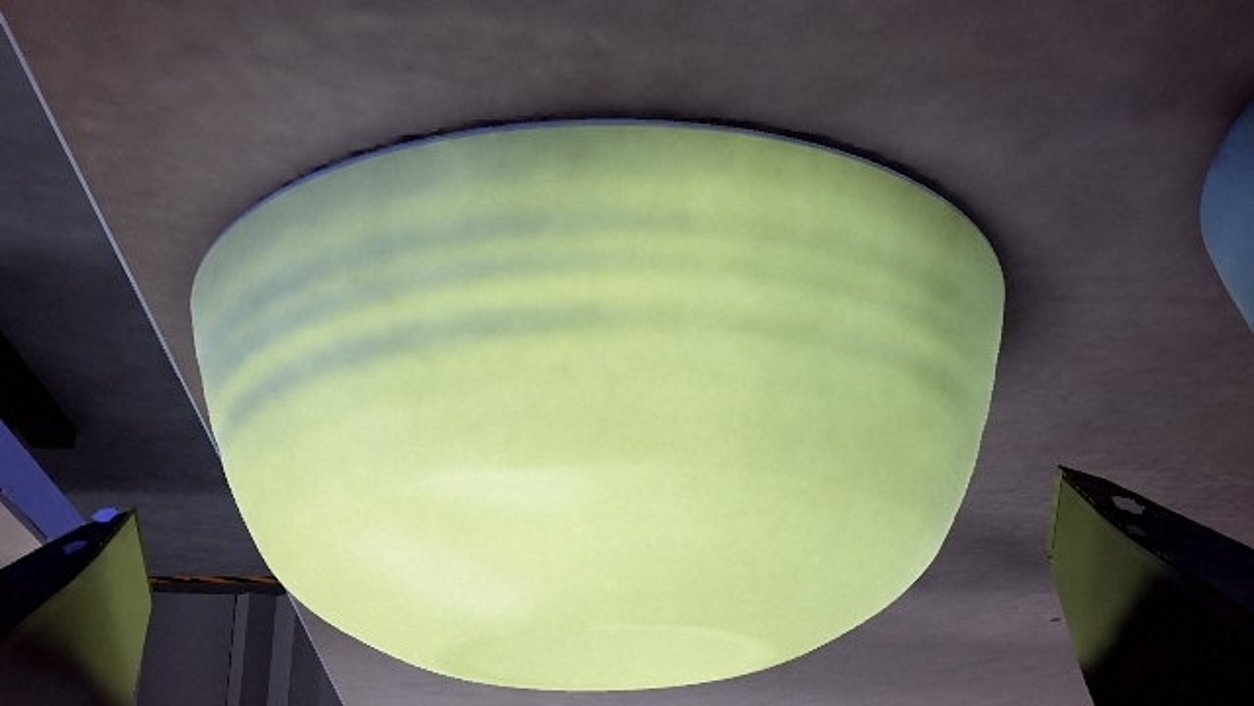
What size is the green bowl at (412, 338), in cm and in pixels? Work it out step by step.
Physical span ≈ 11.4 cm
Edge pixels: (207, 404), (989, 404)
Apparent span = 989 − 207 = 782 px
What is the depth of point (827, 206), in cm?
17.7
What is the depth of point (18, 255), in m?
1.792
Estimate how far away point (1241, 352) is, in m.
0.250
